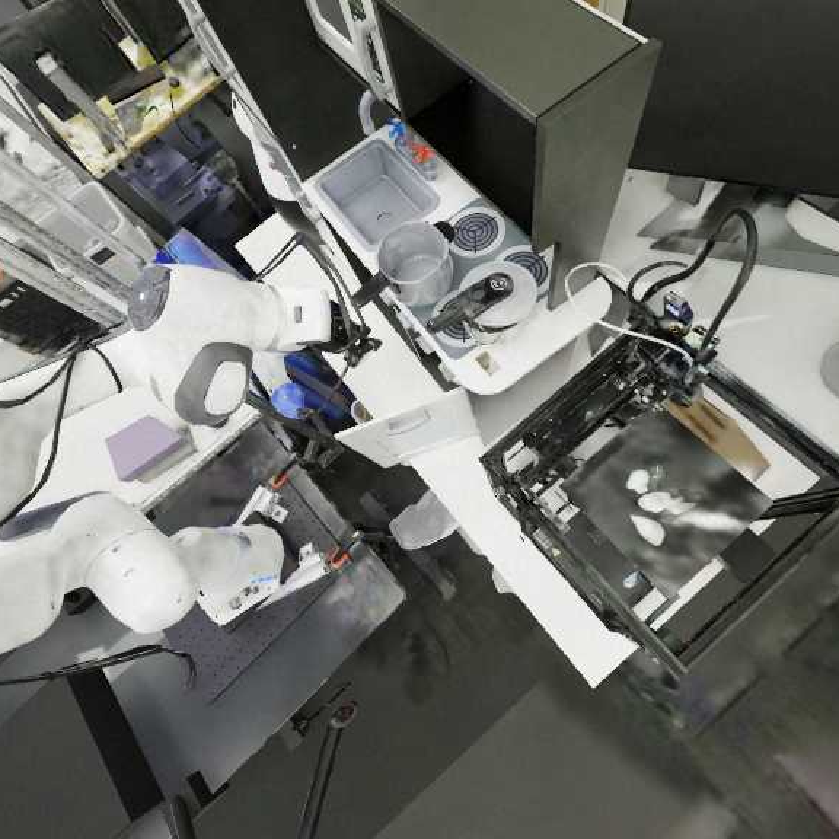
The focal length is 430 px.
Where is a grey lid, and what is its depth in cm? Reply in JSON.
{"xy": [498, 283], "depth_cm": 68.6}
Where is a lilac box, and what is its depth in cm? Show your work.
Location: (124, 453)
Edge pixels: (112, 464), (168, 426)
Size in the image = √((168 - 112)² + (464 - 426)²) = 68 px
True size ≈ 23.1 cm
Depth = focal length · true size / size in the image = 430 · 23.1 / 68 = 146.1 cm
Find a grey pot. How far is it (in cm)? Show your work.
Location: (421, 284)
Edge pixels: (404, 223), (404, 304)
Size in the image = 304 - 223 = 81 px
True size ≈ 13.8 cm
Depth = focal length · true size / size in the image = 430 · 13.8 / 81 = 73.3 cm
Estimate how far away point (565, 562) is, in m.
1.025
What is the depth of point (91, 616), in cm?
107.5
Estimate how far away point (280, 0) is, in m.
0.682
